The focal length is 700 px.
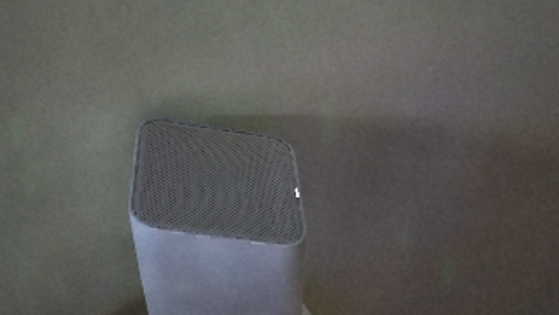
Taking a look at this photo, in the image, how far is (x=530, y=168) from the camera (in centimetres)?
75.0

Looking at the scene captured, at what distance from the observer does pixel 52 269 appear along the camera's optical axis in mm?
516

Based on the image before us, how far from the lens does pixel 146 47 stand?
0.444 metres

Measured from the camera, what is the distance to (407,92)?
0.588m

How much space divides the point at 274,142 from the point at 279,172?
3.0cm

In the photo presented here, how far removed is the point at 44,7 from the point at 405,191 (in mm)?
390

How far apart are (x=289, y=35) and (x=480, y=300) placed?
0.532 meters

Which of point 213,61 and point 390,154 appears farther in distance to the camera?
point 390,154

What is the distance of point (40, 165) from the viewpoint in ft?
1.500

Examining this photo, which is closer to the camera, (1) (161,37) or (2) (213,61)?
(1) (161,37)

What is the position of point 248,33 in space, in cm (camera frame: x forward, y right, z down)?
(47.6, -2.1, -8.3)

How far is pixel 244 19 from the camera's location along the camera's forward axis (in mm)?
468

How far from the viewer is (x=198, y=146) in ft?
1.479

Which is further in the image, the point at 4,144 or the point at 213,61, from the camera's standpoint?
the point at 213,61

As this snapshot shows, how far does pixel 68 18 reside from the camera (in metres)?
0.408

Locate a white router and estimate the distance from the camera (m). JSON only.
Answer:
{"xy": [243, 305], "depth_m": 0.435}

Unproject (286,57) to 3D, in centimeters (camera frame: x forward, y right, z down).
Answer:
(50.4, 0.4, -7.0)

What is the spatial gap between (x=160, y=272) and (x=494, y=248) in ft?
1.710
